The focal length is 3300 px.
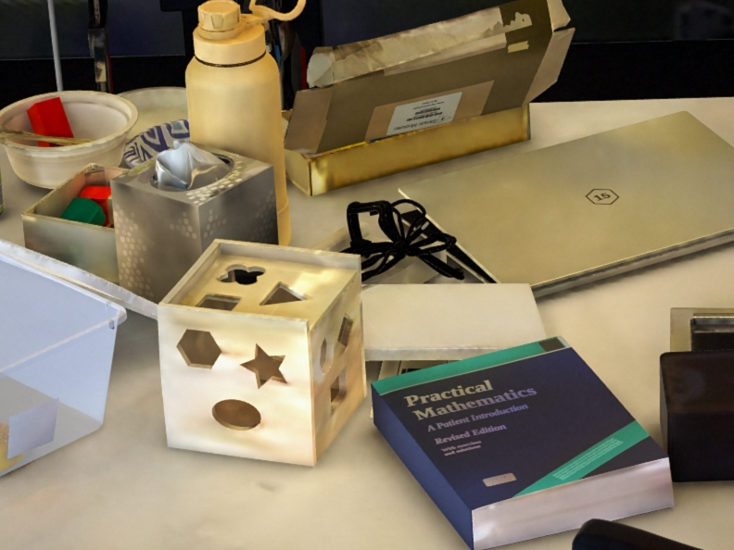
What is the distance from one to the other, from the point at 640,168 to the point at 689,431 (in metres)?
0.579

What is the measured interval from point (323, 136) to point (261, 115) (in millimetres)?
172

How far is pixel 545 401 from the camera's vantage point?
2849mm

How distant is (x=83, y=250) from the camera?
320.2 centimetres

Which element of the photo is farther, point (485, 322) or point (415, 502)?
point (485, 322)

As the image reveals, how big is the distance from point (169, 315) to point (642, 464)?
0.431 m

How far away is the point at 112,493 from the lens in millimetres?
2840

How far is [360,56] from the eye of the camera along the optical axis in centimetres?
326.6

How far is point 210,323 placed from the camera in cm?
283.5

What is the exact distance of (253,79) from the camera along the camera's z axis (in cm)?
314.9

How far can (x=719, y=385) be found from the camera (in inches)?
110.96

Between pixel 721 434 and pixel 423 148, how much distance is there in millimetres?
721

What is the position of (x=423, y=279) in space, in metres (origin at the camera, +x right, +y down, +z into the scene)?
(0.055, 0.004, 3.166)

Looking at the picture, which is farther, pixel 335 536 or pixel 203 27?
pixel 203 27

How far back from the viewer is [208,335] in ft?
9.686

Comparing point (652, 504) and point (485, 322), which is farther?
point (485, 322)

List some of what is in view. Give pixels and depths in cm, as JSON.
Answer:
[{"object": "open cardboard box", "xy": [411, 80], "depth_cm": 330.9}, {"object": "wooden shape sorter cube", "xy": [215, 368], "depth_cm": 285.3}, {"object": "silver laptop", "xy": [639, 173], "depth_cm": 330.2}, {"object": "blue book", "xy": [515, 436], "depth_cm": 280.0}]

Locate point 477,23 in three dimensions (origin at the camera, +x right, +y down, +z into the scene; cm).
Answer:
(11.2, -25.3, 332.0)
